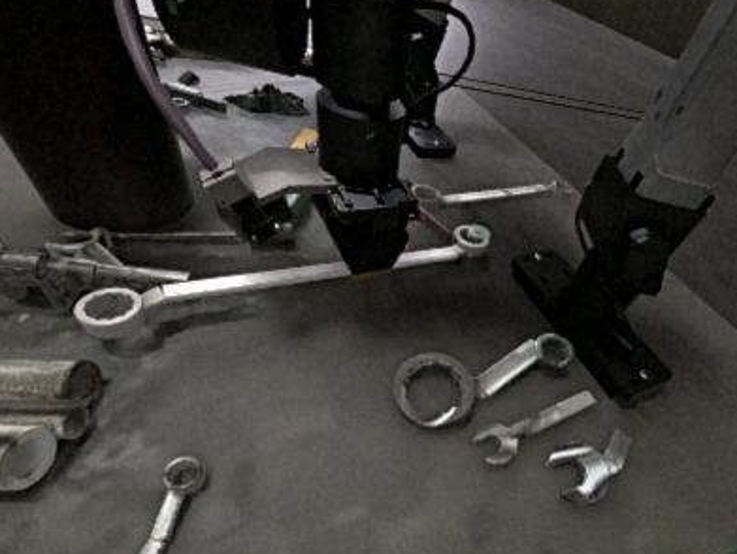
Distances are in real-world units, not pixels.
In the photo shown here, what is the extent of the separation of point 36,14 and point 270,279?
0.654ft

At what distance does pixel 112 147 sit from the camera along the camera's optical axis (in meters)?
0.361

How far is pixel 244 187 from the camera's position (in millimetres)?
246

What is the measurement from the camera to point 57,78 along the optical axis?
32.6 cm

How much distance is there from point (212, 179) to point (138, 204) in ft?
0.616

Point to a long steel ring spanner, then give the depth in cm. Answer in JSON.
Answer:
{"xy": [181, 293], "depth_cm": 30.8}

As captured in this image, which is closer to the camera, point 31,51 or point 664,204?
point 664,204

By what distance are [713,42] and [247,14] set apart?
0.830ft

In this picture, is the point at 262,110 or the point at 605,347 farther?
the point at 262,110

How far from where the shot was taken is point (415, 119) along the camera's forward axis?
633 millimetres

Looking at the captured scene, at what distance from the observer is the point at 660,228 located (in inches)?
9.21

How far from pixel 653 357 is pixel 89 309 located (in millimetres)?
467

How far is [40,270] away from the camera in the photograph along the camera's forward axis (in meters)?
0.319

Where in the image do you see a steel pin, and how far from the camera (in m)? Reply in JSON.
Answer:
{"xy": [14, 385], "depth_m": 0.253}

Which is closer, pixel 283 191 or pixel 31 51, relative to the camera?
pixel 283 191

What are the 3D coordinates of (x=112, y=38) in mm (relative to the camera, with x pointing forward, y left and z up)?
(333, 163, 154)

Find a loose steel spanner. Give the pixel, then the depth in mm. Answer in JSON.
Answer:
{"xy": [479, 385], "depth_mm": 279}

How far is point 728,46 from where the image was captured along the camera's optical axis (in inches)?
7.05

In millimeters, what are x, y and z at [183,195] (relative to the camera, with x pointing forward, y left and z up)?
(428, 166, 68)

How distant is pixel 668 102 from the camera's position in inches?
8.46
